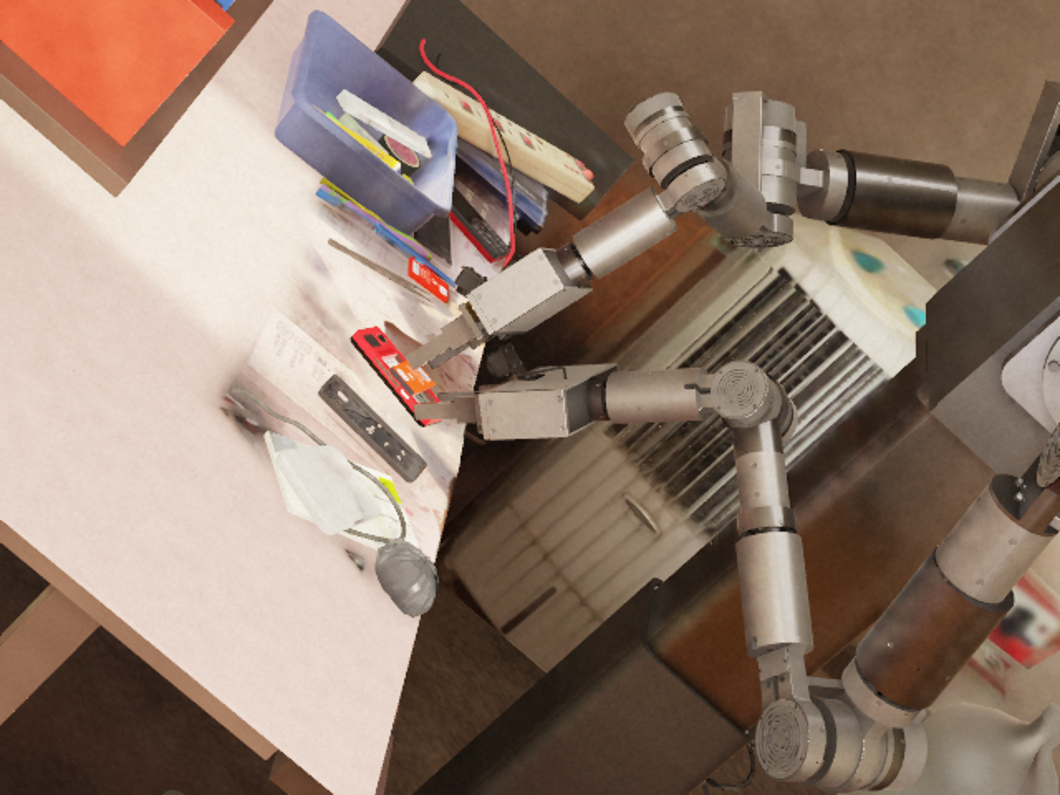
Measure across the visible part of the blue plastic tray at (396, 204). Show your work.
Actual size ≈ 22.7 cm
Opposite edges: (289, 67), (451, 196)
Size in pixels = sqrt((451 - 289)^2 + (196 - 67)^2) = 207 px
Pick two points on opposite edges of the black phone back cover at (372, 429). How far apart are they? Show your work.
Actual size ≈ 12.0 cm
Opposite edges: (326, 382), (418, 475)
Size in pixels = sqrt((418 - 326)^2 + (475 - 382)^2) = 131 px
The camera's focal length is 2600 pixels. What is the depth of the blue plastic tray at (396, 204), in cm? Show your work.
Depth = focal length * actual size / size in pixels = 2600 * 22.7 / 207 = 285.1 cm
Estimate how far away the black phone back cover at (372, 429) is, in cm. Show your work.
Depth = focal length * actual size / size in pixels = 2600 * 12.0 / 131 = 238.2 cm
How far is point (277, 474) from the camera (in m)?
2.194
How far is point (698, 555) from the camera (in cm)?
270.4
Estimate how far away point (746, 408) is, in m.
2.338
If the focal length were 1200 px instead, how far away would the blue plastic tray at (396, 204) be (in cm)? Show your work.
Depth = focal length * actual size / size in pixels = 1200 * 22.7 / 207 = 131.6 cm
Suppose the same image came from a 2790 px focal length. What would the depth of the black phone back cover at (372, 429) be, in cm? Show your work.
Depth = focal length * actual size / size in pixels = 2790 * 12.0 / 131 = 255.6 cm
